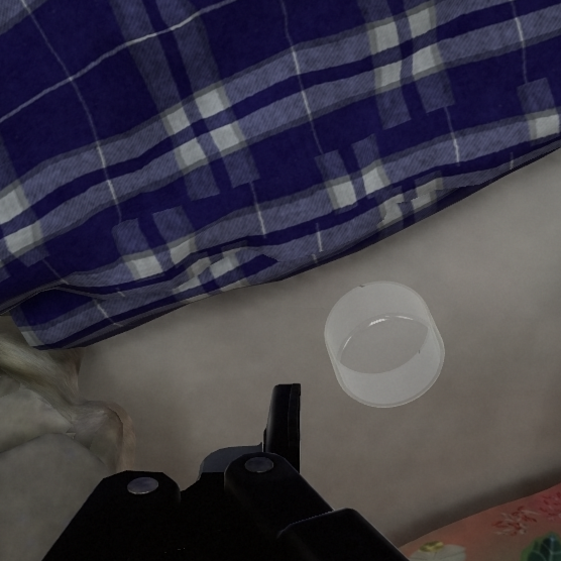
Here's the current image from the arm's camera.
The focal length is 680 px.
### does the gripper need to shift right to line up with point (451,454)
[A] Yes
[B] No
A

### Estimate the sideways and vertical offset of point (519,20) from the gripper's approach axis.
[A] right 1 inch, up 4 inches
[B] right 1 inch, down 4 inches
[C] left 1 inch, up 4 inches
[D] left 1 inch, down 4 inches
A

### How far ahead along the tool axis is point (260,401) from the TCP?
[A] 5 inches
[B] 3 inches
A

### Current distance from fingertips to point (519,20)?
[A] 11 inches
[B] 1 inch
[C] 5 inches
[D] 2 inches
C

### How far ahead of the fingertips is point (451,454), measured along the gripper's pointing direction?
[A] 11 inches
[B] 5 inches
B

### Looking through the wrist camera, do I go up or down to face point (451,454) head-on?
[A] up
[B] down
B

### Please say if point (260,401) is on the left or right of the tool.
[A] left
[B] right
A

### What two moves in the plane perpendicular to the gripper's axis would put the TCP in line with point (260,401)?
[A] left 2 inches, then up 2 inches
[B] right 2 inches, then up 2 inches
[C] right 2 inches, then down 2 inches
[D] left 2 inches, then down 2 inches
D

